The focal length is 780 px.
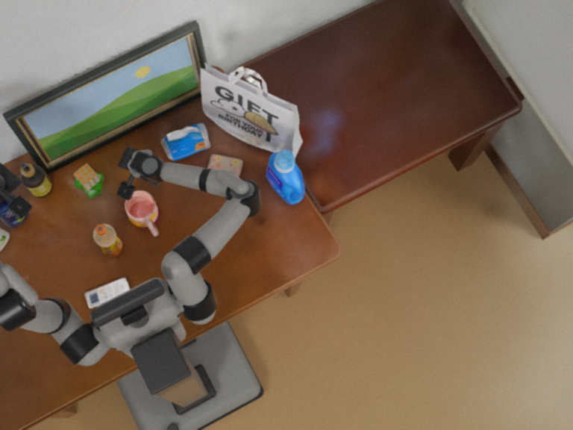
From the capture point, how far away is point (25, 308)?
1690mm

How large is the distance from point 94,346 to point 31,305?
25.6 cm

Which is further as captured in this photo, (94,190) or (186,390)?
(94,190)

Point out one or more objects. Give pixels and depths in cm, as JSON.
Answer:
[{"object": "white gift bag", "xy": [258, 113], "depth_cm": 236.7}, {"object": "blue tissue pack", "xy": [188, 146], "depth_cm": 252.3}, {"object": "blue detergent bottle", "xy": [292, 181], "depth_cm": 238.5}, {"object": "pink mug", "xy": [144, 212], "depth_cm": 249.3}, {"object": "drink bottle", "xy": [107, 242], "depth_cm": 230.5}, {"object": "brown pump bottle", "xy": [43, 184], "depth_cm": 241.7}]

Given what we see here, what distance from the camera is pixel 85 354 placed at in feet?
6.270

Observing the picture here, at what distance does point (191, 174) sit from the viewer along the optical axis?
2086mm

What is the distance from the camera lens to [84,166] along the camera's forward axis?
8.000 ft

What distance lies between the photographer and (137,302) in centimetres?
180.4

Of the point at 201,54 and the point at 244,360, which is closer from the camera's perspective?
the point at 201,54

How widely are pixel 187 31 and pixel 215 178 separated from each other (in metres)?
0.515

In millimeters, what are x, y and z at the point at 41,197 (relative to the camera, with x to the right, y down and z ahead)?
(-785, -56, 2493)

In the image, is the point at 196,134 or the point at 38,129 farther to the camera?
the point at 196,134

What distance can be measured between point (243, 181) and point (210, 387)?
1106 mm

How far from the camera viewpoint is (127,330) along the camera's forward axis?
192.2 cm

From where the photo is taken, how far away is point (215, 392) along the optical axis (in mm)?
2841

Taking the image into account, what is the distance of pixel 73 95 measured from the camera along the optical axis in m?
2.292

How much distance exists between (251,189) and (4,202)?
0.787 meters

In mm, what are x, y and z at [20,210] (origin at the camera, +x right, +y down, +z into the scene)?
(-626, -10, 1834)
